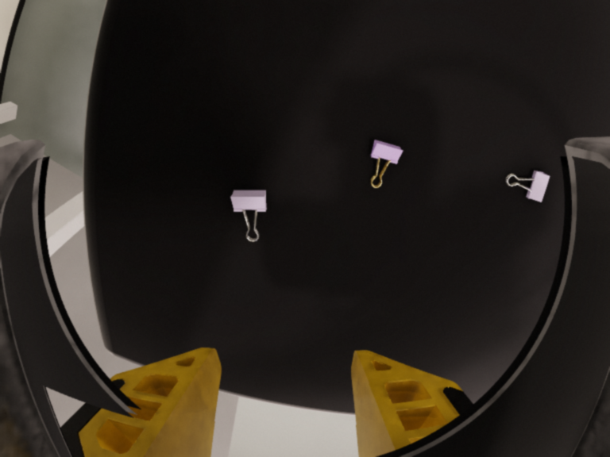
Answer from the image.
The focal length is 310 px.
Along the gripper's pointing direction, would the purple binder clip seen at (x=241, y=203) lie beyond a 2 in advance? True or false?
Answer:
True
Along the gripper's pointing direction, would the point at (x=396, y=299) lie beyond a 6 in advance? True or false?
Answer:
False
Along the gripper's pointing direction, would the point at (x=117, y=348) lie beyond a 8 in advance? True or false?
Answer:
False
Along the gripper's pointing direction, would the point at (x=195, y=188) lie beyond a 9.5 in advance? True or false?
Answer:
False
